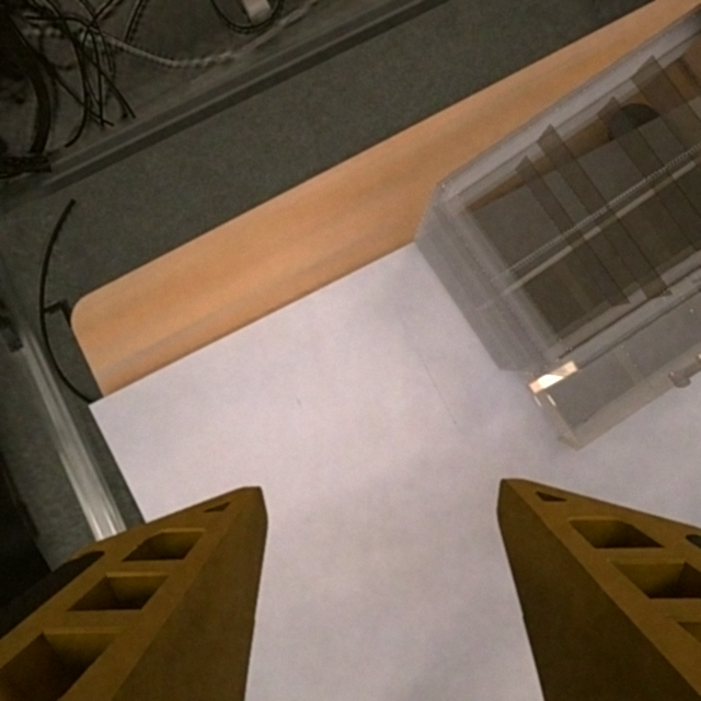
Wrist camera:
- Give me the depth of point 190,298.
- The distance from the camera to point 190,298 is 330 mm.
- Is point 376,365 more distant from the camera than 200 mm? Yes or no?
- yes
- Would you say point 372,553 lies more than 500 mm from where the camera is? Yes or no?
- no
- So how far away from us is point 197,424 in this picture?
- Measured from the camera, point 197,424 is 307 mm away.
